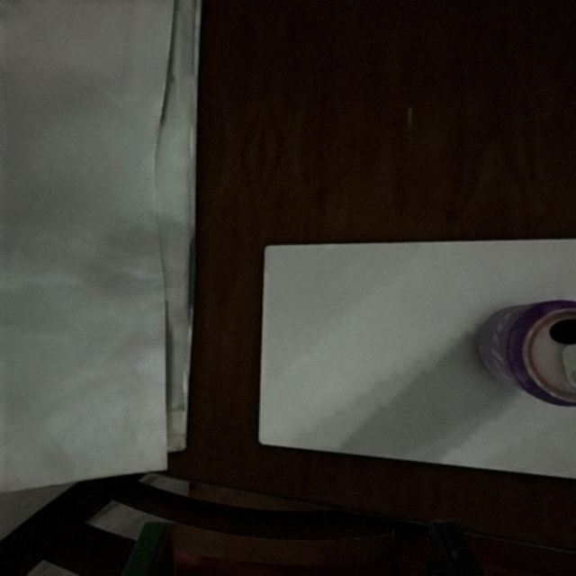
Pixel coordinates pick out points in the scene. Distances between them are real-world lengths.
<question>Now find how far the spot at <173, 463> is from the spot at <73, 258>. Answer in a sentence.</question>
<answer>I get 0.235 metres.</answer>
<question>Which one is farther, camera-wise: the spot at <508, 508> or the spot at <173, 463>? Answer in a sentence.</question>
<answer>The spot at <173, 463> sits farther back.</answer>
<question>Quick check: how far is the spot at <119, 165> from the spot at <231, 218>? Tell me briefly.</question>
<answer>Approximately 0.122 metres.</answer>
